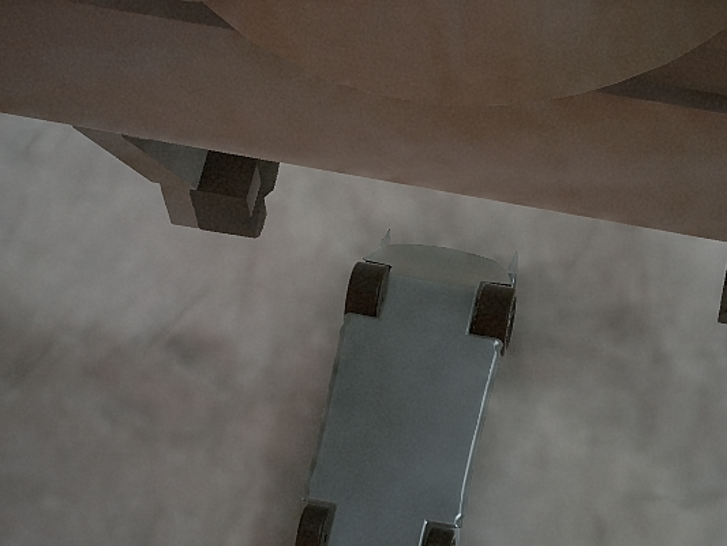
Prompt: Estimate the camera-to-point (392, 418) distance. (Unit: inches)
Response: 17.0

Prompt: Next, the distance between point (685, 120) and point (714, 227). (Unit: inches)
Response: 1.1

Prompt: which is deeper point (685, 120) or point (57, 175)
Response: point (57, 175)

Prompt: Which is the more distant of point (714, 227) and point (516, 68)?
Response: point (714, 227)

